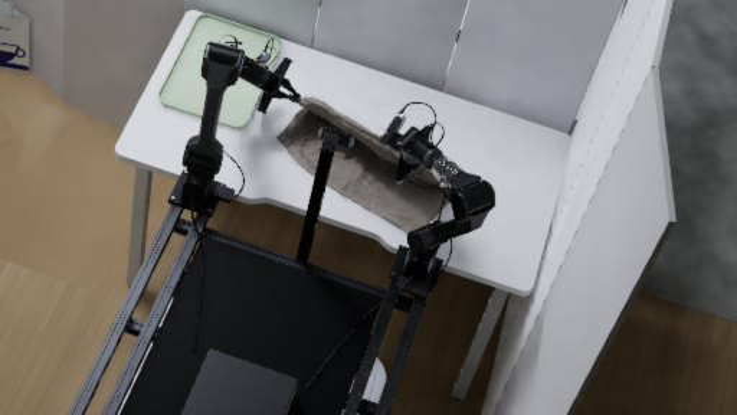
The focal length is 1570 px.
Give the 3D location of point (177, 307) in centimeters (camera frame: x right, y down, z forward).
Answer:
(-48.2, 25.3, 397.5)

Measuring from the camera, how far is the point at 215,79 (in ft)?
12.82

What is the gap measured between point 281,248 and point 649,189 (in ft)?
6.82

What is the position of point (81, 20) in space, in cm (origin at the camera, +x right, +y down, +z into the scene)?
(-89.3, -57.9, 489.4)

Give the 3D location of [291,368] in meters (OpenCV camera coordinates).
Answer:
(-0.192, 0.400, 3.923)

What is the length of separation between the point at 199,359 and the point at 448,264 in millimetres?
744

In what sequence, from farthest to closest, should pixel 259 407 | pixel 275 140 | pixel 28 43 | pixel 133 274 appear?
pixel 28 43 → pixel 133 274 → pixel 275 140 → pixel 259 407

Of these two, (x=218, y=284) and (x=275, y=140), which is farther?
(x=275, y=140)

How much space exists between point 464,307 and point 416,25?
1.02m

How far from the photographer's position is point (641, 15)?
3779 millimetres

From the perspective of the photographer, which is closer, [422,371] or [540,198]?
[540,198]

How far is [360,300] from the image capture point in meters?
4.08

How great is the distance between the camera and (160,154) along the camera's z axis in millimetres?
4277

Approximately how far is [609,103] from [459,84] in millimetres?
761

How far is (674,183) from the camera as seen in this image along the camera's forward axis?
5472mm

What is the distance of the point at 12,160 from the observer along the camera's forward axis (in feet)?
16.59

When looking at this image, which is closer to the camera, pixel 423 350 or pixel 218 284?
pixel 218 284

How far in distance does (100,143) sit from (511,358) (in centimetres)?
164.8

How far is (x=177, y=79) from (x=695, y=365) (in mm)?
1892

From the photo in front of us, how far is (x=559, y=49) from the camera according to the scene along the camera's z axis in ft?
14.26

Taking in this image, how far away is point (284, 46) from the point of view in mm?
4598

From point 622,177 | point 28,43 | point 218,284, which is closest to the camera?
point 622,177

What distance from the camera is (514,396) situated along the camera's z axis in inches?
161.23
